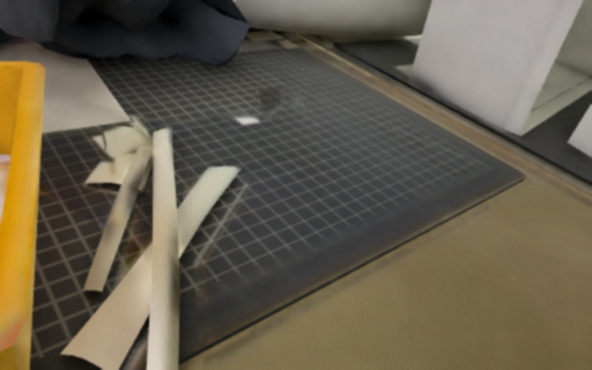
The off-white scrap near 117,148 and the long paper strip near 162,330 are 13.4 centimeters apart.
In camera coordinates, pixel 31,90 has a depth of 19.1 centimeters.
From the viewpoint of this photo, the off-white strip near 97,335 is 16.0 centimeters away.
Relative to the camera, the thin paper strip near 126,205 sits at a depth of 21.8 centimeters.
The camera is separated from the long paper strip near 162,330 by 16.4 centimeters.
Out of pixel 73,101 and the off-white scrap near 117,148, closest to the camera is the off-white scrap near 117,148.
